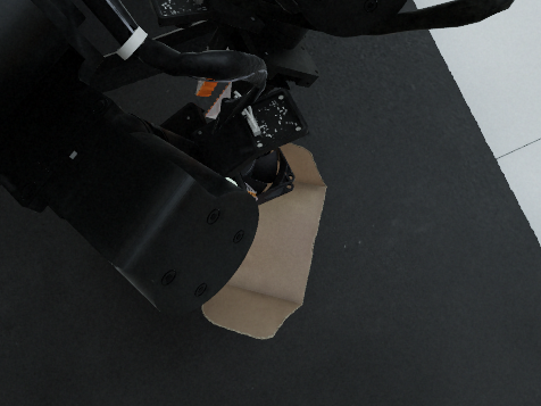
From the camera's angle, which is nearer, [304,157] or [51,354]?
[304,157]

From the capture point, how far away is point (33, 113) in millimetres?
150

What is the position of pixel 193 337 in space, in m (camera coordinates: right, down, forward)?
(-0.117, 0.203, 0.593)

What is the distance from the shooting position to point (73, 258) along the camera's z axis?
58.0 cm

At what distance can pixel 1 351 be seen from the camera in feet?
1.82

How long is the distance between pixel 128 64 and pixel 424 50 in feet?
1.71

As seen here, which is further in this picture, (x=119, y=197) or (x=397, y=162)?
(x=397, y=162)

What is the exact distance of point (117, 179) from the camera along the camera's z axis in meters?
0.12

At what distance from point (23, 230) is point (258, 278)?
0.37 meters

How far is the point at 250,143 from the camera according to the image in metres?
0.24

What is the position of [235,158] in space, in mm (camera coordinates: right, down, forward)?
(-22, -28, 240)

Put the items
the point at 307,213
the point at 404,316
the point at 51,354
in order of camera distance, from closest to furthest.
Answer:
1. the point at 307,213
2. the point at 51,354
3. the point at 404,316

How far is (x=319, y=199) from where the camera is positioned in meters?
0.53

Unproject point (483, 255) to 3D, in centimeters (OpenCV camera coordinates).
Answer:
(35.3, 8.5, 66.4)

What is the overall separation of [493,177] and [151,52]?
68.6cm

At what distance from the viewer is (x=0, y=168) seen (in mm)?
144

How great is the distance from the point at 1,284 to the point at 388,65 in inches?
28.39

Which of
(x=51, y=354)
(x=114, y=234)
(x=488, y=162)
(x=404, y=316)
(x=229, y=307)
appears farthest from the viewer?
(x=488, y=162)

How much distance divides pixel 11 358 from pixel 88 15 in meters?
0.53

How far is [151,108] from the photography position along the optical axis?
615mm

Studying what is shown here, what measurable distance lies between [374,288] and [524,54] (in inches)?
20.70

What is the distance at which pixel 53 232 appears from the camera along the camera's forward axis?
0.58 metres

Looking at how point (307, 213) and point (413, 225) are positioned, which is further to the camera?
point (413, 225)
